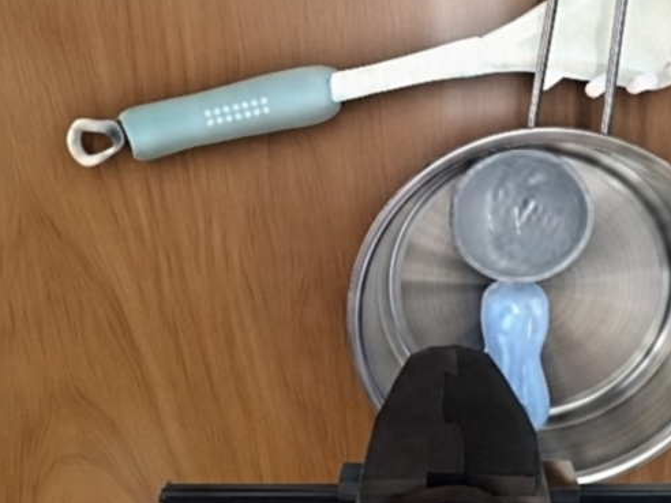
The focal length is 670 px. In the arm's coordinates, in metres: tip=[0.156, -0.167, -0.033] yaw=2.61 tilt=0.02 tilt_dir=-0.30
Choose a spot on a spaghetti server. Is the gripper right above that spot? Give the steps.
Spaghetti server: at (272, 109)
Spot straight below the gripper: (448, 317)
Gap right in the picture ~ -0.045 m
Gap up in the picture ~ 0.061 m
Picture right, in the arm's axes = (cos(yaw), sin(yaw)) = (cos(2.61), sin(2.61)) = (-0.862, 0.507)
Picture up, in the arm's axes = (-sin(yaw), cos(yaw)) = (-0.507, -0.862)
Move = gap right * picture right + gap up * picture up = -0.045 * (-0.862, 0.507) + 0.061 * (-0.507, -0.862) = (0.008, -0.075) m
Target = tip + move = (0.156, -0.167) + (0.008, -0.075) = (0.164, -0.242) m
Distance to move = sqrt(0.008**2 + (-0.075)**2) = 0.075 m
Lined up (within 0.02 m)? 0.075 >= 0.02, so no
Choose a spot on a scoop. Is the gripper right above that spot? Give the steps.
Scoop: at (510, 194)
Spot straight below the gripper: (448, 317)
Gap right in the picture ~ 0.016 m
Gap up in the picture ~ 0.037 m
Picture right, in the arm's axes = (cos(yaw), sin(yaw)) = (cos(2.61), sin(2.61)) = (-0.862, 0.507)
Picture up, in the arm's axes = (-sin(yaw), cos(yaw)) = (-0.507, -0.862)
Move = gap right * picture right + gap up * picture up = 0.016 * (-0.862, 0.507) + 0.037 * (-0.507, -0.862) = (-0.033, -0.024) m
Target = tip + move = (0.156, -0.167) + (-0.033, -0.024) = (0.123, -0.191) m
Distance to move = sqrt((-0.033)**2 + (-0.024)**2) = 0.041 m
Lined up (within 0.02 m)? 0.041 >= 0.02, so no
